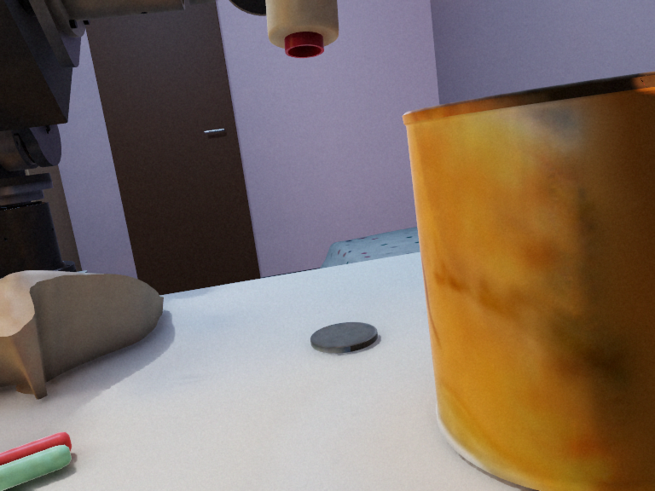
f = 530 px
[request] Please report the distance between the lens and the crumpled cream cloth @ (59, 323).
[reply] 12.8 in
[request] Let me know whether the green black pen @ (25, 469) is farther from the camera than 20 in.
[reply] no
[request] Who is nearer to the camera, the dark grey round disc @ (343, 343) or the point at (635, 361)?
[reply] the point at (635, 361)
